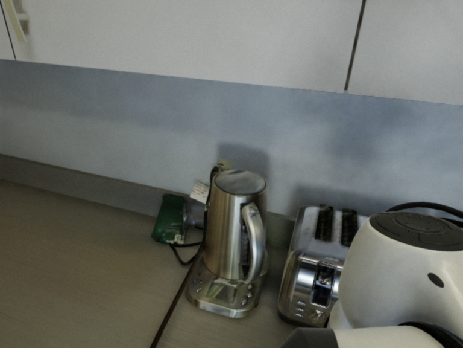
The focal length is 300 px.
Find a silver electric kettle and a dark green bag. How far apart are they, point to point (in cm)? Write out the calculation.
Silver electric kettle: pixel (236, 240), depth ≈ 65.8 cm
Dark green bag: pixel (176, 218), depth ≈ 88.2 cm
Offset in the image plane ≈ 17.4 cm
Depth offset = 88.2 - 65.8 = 22.4 cm
Total distance = sqrt(offset in the image plane^2 + depth offset^2) = sqrt(17.4^2 + 22.4^2) = 28.4 cm
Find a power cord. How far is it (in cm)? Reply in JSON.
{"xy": [196, 257], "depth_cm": 70.4}
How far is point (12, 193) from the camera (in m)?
1.054
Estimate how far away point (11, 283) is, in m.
0.701
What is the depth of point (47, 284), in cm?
70.2
